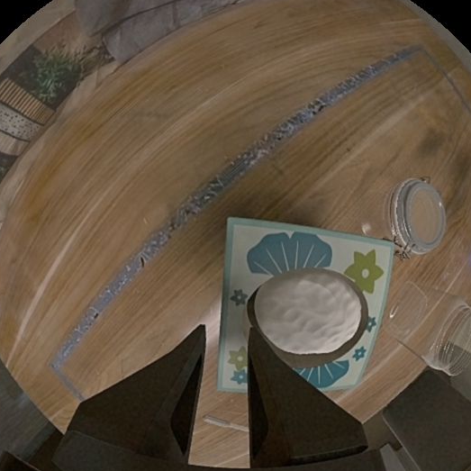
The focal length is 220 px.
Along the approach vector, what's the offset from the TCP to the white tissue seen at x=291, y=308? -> 1.5 centimetres.
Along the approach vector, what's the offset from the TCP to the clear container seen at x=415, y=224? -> 8.0 centimetres.
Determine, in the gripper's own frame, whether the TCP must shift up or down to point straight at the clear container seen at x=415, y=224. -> Up.
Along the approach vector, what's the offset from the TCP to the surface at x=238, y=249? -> 2.7 centimetres.
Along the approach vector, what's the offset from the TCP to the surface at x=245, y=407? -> 8.4 centimetres.
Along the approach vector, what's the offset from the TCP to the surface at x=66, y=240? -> 15.3 centimetres.
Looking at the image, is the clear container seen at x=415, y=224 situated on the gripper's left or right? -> Right.
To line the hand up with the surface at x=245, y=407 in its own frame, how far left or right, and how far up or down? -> 2.0 centimetres right and 23.2 centimetres down.
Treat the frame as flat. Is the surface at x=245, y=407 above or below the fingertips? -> Below.
